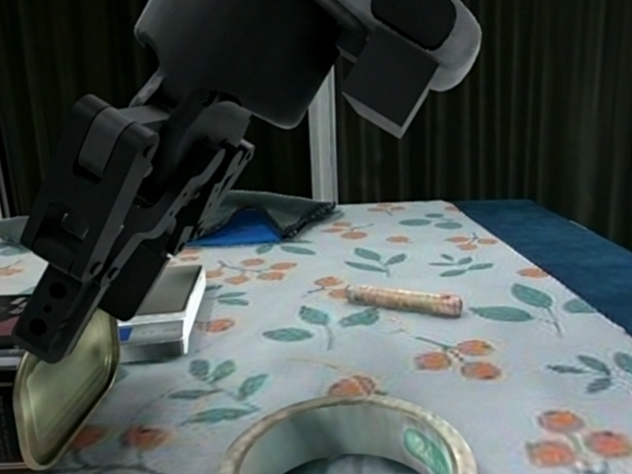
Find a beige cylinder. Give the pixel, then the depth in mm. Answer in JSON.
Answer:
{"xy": [395, 300], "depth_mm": 399}

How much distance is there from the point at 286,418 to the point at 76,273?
10.0 cm

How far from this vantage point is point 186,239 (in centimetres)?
29.2

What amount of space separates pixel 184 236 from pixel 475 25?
169 mm

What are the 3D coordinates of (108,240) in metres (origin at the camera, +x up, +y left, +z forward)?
(-0.001, 0.070, 0.202)

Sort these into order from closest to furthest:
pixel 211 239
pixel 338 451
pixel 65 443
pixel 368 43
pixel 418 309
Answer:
1. pixel 368 43
2. pixel 338 451
3. pixel 65 443
4. pixel 418 309
5. pixel 211 239

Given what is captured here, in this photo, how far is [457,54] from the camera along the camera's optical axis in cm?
19.7

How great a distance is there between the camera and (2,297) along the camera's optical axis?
30.3 centimetres

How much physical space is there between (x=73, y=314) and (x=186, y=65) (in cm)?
10.4

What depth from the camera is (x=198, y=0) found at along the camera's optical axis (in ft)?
0.666

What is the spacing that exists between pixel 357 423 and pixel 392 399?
18 mm

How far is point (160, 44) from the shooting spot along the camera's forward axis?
208 mm

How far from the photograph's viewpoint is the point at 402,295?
0.397 m

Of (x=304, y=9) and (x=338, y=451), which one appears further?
(x=338, y=451)

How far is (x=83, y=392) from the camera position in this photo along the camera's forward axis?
294mm

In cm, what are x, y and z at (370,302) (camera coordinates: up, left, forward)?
(-4.7, -4.0, 41.0)

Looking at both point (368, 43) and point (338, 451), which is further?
point (338, 451)

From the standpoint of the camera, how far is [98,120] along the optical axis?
18.1 cm
